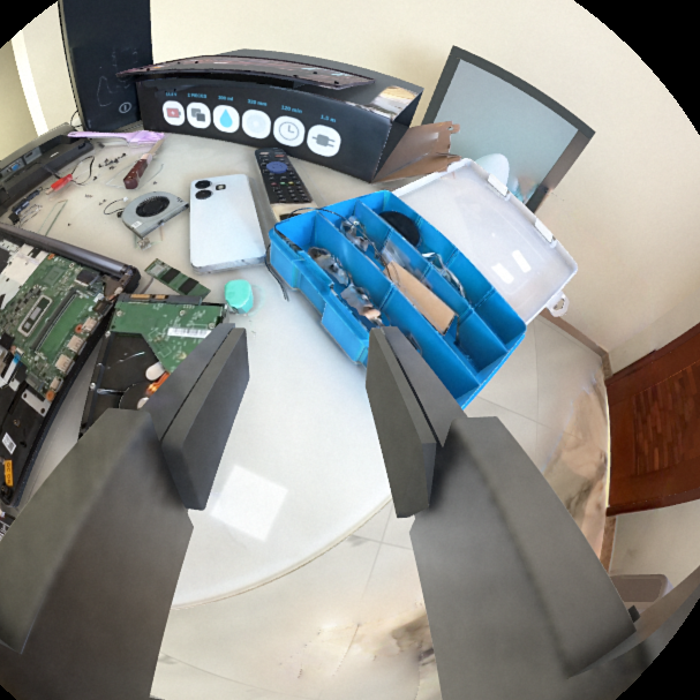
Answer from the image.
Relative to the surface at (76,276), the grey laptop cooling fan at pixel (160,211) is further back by 0.07 meters.
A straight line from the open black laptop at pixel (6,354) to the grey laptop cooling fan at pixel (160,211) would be 0.23 meters long.
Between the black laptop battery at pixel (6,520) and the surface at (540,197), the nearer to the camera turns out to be the black laptop battery at pixel (6,520).
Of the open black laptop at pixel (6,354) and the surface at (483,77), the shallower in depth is the open black laptop at pixel (6,354).
